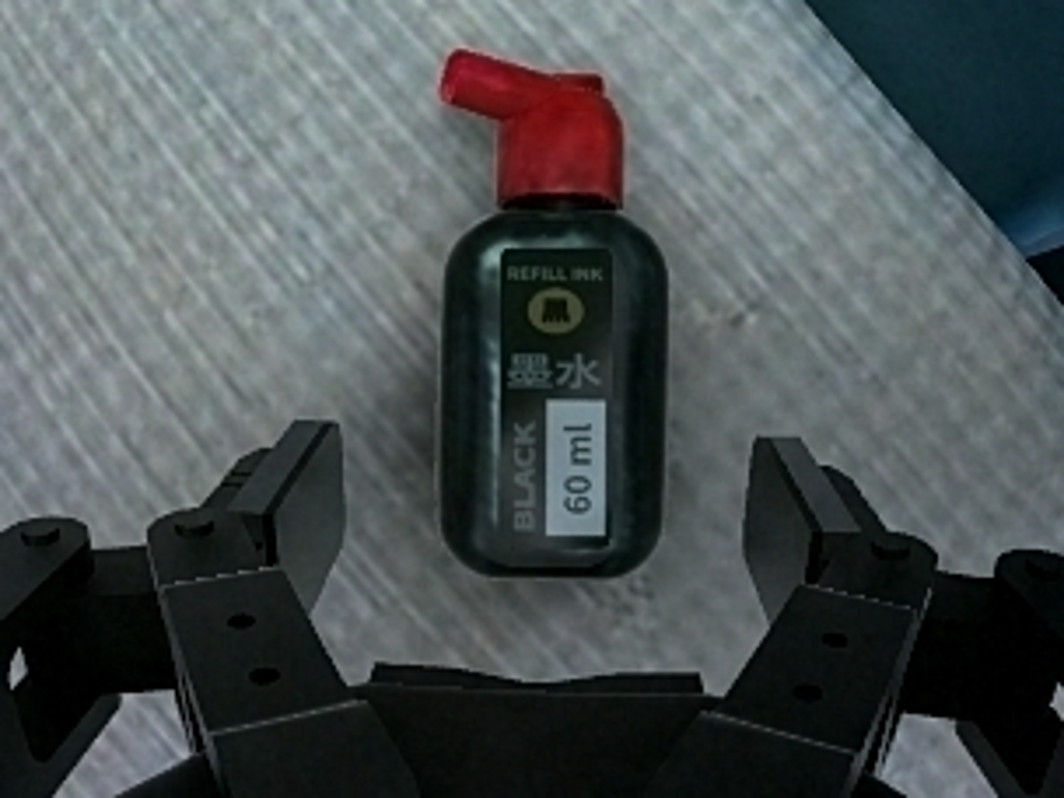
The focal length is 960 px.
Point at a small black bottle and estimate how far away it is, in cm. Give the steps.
Location: (509, 498)
Opposite edges: (437, 386), (667, 386)
Apparent size = 667 - 437 = 230 px
Physical size ≈ 4.7 cm
Distance from the camera = focal length * physical size / apparent size = 960 * 4.7 / 230 = 19.6 cm
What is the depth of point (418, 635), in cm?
21.3
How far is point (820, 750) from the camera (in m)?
0.062
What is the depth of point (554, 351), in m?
0.191
